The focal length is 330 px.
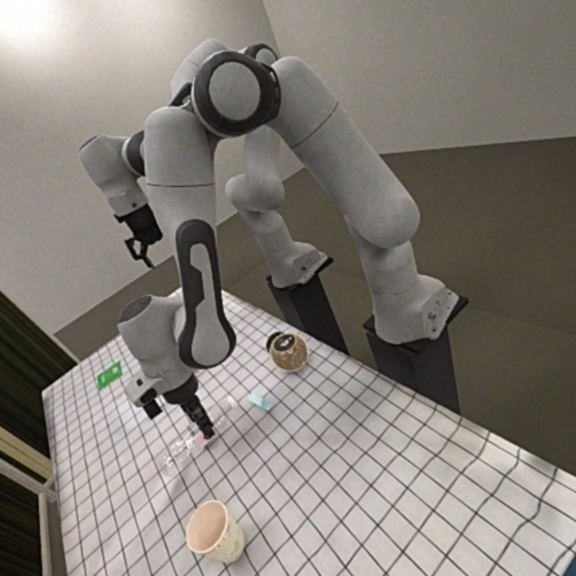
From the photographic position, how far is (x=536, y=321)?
1538 millimetres

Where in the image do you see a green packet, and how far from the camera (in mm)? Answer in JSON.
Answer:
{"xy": [111, 373], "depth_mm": 1165}

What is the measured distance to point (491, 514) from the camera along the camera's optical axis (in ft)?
1.61

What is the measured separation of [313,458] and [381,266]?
0.41 metres

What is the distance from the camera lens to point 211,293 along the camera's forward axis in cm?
54.5

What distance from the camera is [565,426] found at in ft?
3.83

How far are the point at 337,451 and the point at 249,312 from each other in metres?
0.60

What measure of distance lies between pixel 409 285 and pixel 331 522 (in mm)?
470

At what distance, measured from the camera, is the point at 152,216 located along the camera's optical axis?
2.889ft

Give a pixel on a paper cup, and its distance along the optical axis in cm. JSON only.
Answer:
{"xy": [208, 527], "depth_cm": 58.2}

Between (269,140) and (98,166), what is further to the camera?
(269,140)

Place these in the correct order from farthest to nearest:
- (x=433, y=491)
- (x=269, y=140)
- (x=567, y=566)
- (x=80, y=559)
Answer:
(x=269, y=140), (x=80, y=559), (x=433, y=491), (x=567, y=566)

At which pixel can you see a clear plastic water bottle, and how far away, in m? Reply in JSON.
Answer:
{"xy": [186, 438], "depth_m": 0.743}

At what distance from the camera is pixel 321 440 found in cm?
68.5

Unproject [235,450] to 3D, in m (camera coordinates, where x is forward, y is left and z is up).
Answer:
(0.741, 0.116, -0.359)

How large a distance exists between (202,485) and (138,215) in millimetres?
651

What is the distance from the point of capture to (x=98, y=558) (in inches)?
26.05

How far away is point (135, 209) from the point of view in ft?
2.76

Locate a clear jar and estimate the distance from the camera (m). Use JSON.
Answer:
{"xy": [295, 348], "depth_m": 0.829}

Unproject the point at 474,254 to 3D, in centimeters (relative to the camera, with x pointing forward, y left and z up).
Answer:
(206.8, -115.2, 21.0)

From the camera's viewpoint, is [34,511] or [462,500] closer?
[462,500]
